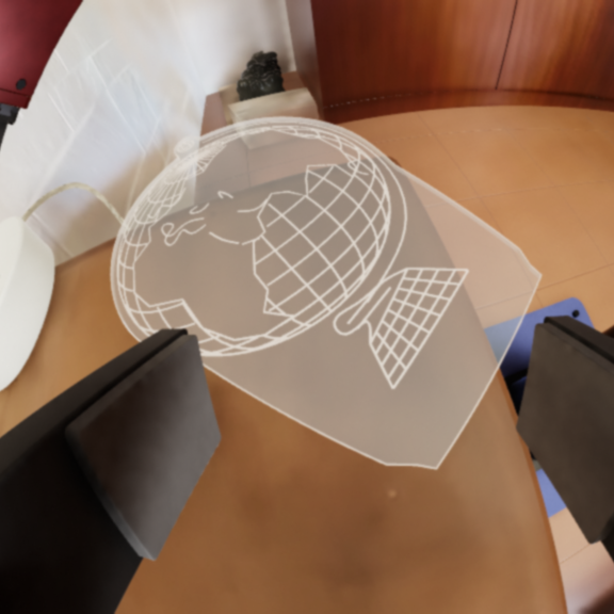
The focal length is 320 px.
State whether the white lamp cord appears left or right of the gripper.
1. left
2. right
Answer:
1
Could you work out how far sideways the hand must move to line up with the clear acrylic globe plate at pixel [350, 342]?
Answer:
5 millimeters left.
Would the white lamp cord remain out ahead of the end effector after it moves 220 millimeters forward?
1. Yes
2. No
Answer:
2
How far forward, along the gripper's axis, is the clear acrylic globe plate from the tips of the jaws?
1. 40 millimeters
2. 22 millimeters
Answer:
1
